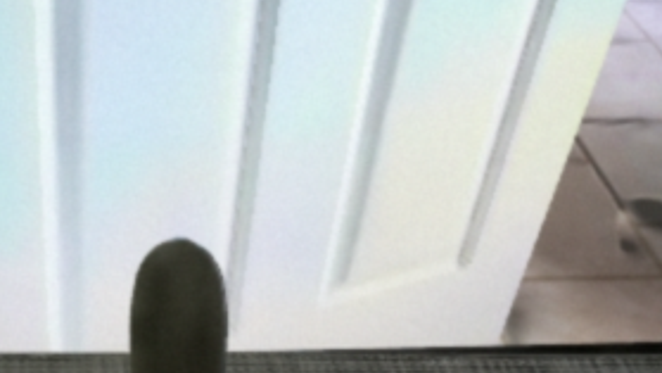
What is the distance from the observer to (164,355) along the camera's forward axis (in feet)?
0.474

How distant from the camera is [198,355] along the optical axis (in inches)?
5.74

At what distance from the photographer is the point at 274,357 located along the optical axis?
1.249 feet

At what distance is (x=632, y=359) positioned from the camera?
410 mm

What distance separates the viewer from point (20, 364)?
35.7 cm
